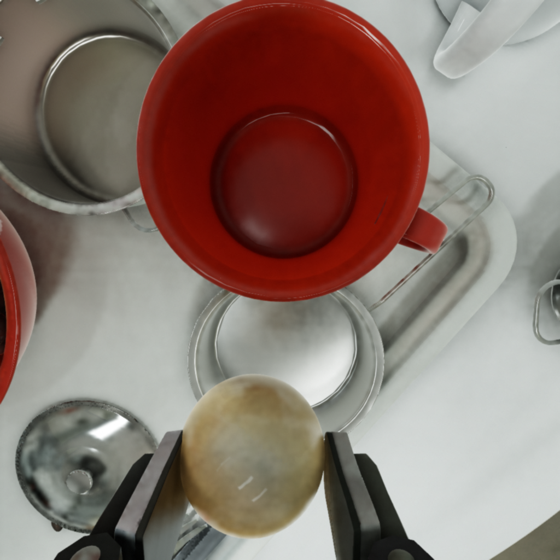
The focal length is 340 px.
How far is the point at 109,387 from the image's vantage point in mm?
206

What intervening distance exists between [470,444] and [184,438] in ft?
0.653

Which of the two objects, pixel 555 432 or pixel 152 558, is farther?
pixel 555 432

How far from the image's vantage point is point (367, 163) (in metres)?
0.153

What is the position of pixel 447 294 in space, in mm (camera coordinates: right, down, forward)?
(88, 8, 178)

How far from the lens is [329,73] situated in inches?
4.90

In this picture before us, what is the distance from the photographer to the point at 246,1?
9.6 cm

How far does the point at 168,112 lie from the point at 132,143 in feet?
0.286

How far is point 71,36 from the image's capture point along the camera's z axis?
0.168 m

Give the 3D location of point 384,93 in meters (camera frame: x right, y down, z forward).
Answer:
(0.033, -0.060, 0.107)

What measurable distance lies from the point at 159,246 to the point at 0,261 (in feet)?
0.234

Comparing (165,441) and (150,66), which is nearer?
(165,441)

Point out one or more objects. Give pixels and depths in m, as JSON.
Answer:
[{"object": "red mug", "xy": [320, 182], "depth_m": 0.181}, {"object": "egg", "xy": [231, 464], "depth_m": 0.078}]

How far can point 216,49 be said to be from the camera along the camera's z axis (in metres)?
0.104

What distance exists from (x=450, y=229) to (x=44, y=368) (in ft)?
0.824

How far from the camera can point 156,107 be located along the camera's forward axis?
4.03 inches

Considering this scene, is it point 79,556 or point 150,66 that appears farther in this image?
point 150,66

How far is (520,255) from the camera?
0.193 metres
